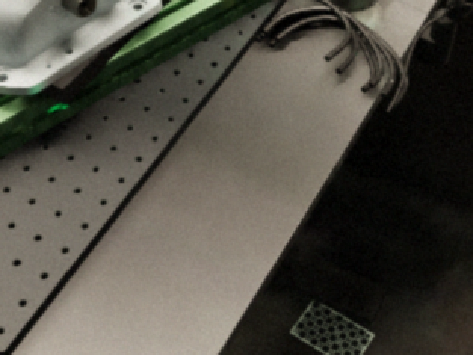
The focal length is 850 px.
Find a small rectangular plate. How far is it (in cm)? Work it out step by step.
Pixel: (340, 346)
Edge pixels: (302, 315), (362, 353)
Size in the image = √((362 − 302)² + (353 − 315)²) = 71 px
Real size ≈ 12.1 cm
Depth = focal length × real size ÷ size in the image = 850 × 12.1 ÷ 71 = 144.9 cm
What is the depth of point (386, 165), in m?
1.694
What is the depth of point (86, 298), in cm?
65.6
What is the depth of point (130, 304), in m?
0.656
